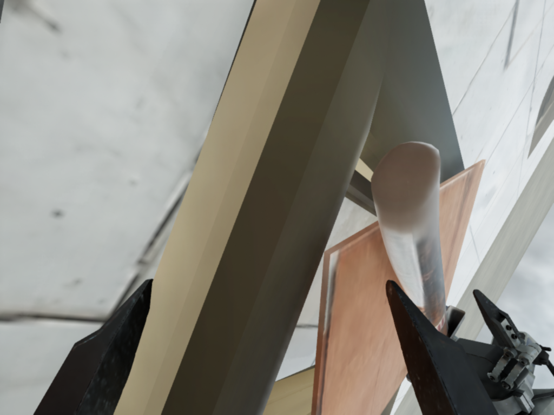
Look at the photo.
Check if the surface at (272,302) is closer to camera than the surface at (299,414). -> Yes.
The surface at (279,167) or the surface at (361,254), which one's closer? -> The surface at (279,167).
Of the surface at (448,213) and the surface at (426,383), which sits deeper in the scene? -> The surface at (448,213).
